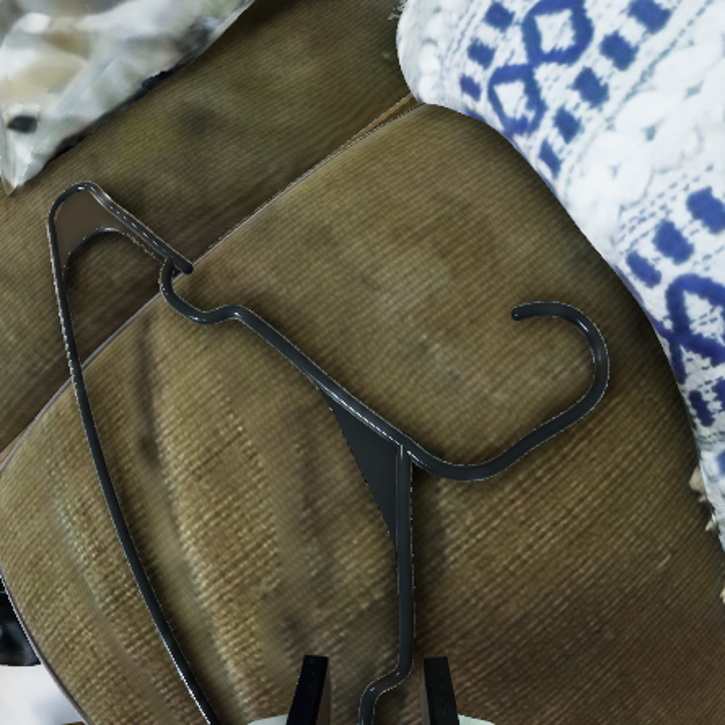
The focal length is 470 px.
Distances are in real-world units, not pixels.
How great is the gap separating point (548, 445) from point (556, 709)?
0.121 m

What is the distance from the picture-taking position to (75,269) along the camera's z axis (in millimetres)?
226

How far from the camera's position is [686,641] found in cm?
15.9

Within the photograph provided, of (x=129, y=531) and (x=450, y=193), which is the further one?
(x=450, y=193)

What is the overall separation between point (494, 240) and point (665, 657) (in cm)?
21.7

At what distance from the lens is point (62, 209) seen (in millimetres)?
228

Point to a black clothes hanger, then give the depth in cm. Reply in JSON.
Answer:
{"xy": [388, 466], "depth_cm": 18.3}

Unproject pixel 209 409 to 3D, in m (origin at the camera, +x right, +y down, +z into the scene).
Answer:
(-0.068, 0.021, 0.200)

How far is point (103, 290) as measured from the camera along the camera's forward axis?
230mm

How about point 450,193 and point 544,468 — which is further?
point 450,193

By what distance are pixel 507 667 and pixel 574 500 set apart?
77mm

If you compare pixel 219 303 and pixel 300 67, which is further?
pixel 300 67

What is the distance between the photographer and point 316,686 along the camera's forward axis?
0.343 ft

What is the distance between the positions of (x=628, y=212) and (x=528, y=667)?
0.623ft

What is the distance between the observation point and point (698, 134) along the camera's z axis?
0.403 ft

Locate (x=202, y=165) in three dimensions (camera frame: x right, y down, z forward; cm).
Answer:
(-9.3, -11.3, 24.6)

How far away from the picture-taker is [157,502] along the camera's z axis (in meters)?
0.192

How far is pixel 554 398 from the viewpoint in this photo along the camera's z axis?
0.190 meters
